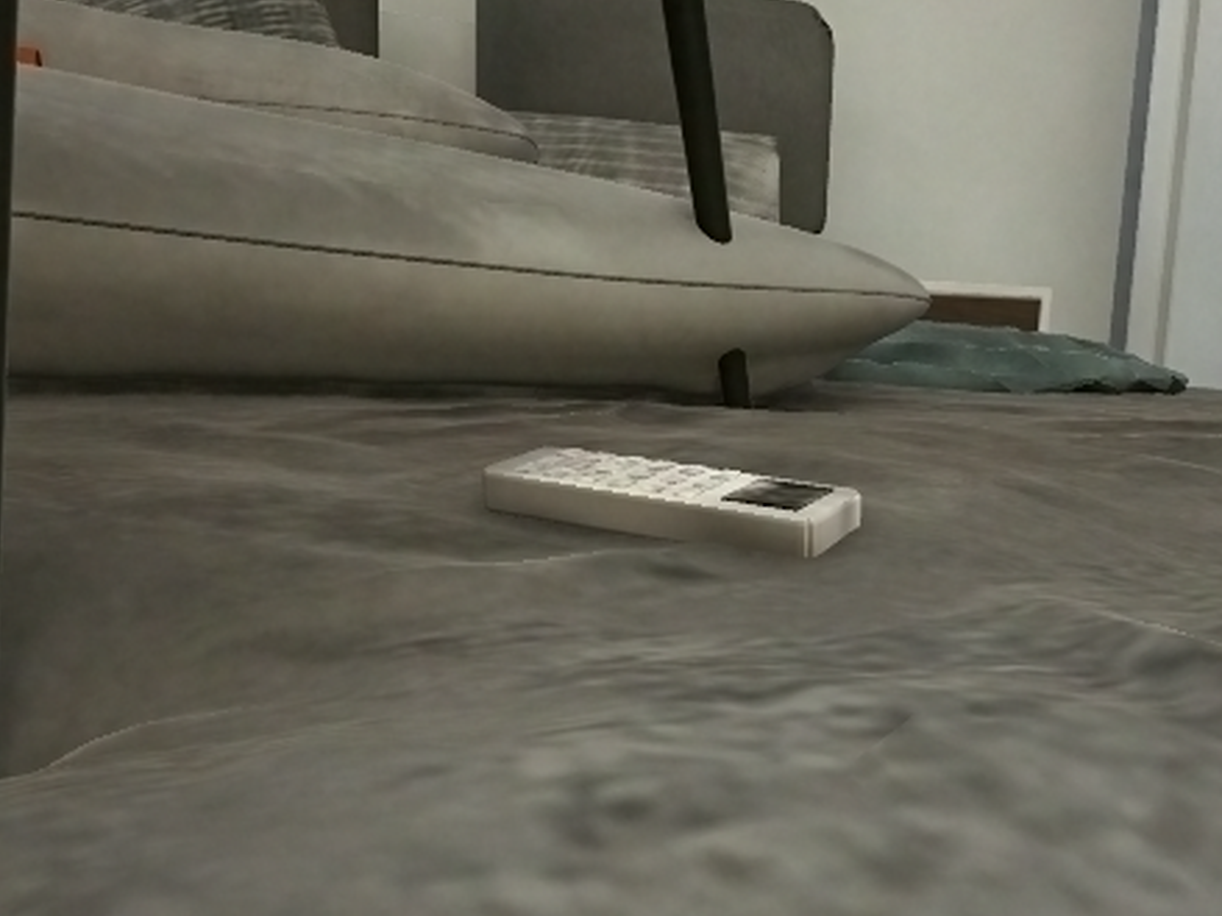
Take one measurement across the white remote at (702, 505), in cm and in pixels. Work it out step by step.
Actual size ≈ 14.3 cm
Opposite edges: (481, 474), (857, 528)
Size in the image = √((857 - 481)² + (528 - 474)²) = 380 px
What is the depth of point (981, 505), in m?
0.49
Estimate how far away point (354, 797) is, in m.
0.21
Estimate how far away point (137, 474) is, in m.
0.45
